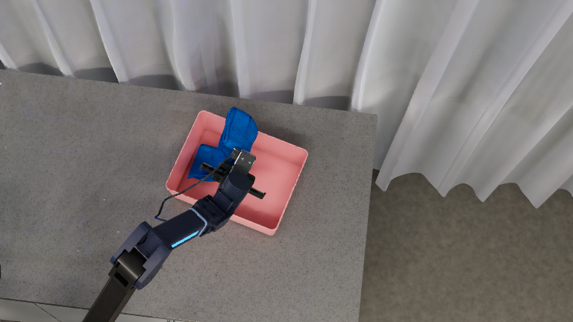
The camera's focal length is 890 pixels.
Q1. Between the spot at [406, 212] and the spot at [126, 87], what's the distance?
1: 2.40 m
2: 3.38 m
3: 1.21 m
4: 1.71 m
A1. 3

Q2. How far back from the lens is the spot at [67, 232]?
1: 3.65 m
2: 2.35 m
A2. 2

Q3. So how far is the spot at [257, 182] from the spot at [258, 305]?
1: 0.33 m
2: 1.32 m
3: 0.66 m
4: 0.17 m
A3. 1

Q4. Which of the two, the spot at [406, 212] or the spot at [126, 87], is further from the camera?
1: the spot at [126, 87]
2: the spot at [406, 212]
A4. 2

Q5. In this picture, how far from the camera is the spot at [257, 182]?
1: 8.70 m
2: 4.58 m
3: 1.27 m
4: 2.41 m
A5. 4

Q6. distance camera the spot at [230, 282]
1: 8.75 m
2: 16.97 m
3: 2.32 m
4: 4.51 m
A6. 3

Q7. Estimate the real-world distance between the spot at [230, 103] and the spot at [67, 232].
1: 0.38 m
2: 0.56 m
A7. 2

